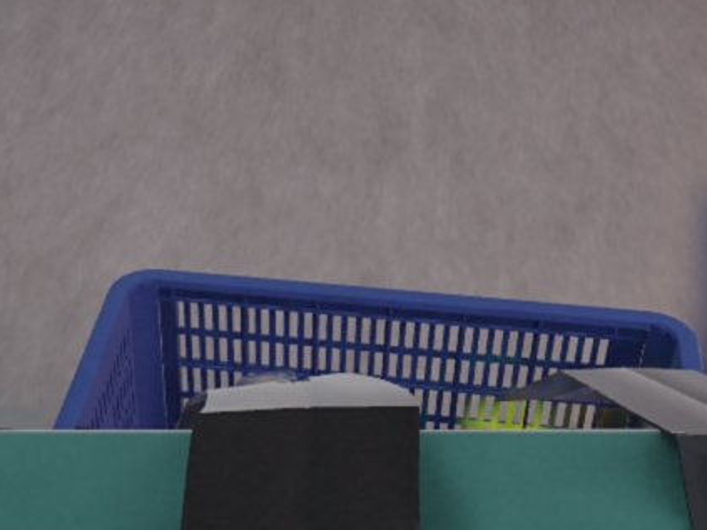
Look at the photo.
Check if pixel (259, 285) is closer to camera than pixel (550, 479). Reply YES or NO.
NO.
What's the camera's distance to pixel (129, 320)? In mm, please.
1534 millimetres.
Find the real distance, not the image one, between pixel (259, 285) and pixel (358, 300). In mm, please.
106 millimetres.
Is pixel (355, 504) in front of pixel (649, 418), as seen from the camera? Reply YES or NO.
YES.
Guess how far pixel (689, 525) is from the lens. In mm, please.
227 millimetres.
From the camera, how far is pixel (358, 300)? In mm, please.
1527 millimetres.
Pixel (689, 525) to pixel (355, 504), how far? In mm, please.
59 millimetres.
